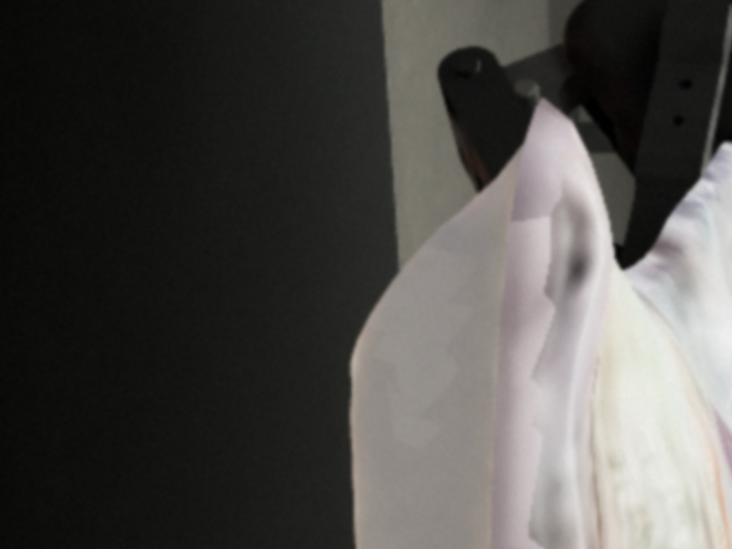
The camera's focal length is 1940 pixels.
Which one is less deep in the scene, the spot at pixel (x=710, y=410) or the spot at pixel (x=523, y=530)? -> The spot at pixel (x=523, y=530)
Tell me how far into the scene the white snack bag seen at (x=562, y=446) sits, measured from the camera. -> ~14.6cm
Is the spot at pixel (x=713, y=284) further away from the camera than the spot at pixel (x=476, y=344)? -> Yes
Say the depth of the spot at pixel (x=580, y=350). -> ~14.5cm
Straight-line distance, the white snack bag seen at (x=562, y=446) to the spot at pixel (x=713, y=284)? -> ~10.7cm
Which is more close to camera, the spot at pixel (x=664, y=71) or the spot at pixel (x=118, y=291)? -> The spot at pixel (x=664, y=71)
